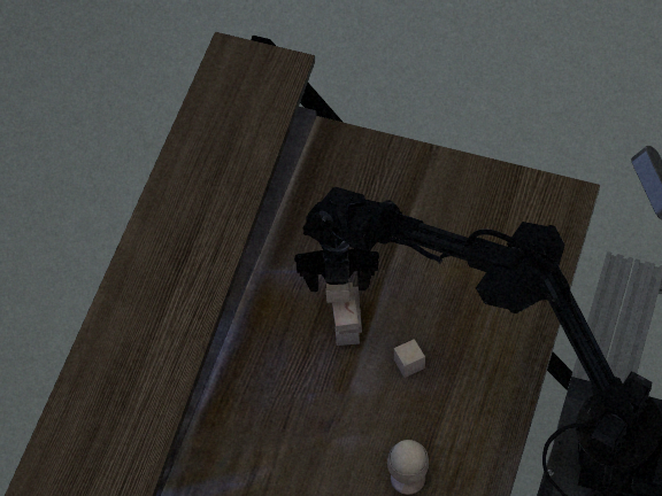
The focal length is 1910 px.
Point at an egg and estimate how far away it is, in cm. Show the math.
Location: (409, 457)
Opposite edges: (390, 456), (426, 456)
Span in pixels = 426 - 390 = 36 px
Physical span: about 4.2 cm
Depth = focal length * physical span / span in pixels = 1910 * 4.2 / 36 = 222.8 cm
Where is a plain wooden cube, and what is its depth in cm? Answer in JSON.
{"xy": [406, 363], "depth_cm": 238.1}
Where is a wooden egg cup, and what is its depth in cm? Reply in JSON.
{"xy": [413, 481], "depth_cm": 227.9}
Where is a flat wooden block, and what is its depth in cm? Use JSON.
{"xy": [344, 317], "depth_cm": 238.0}
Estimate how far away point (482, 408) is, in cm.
238.3
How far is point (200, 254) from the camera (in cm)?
234.1
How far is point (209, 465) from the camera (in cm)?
233.4
